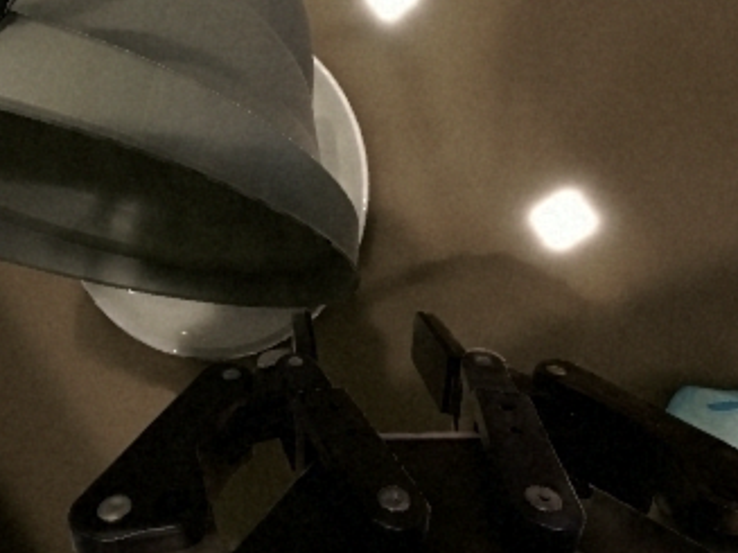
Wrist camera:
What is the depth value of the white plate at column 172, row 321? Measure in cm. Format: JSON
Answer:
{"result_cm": 26.5}
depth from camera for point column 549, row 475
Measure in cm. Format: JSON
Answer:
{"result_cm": 8.5}
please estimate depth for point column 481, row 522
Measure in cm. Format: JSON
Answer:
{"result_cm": 8.0}
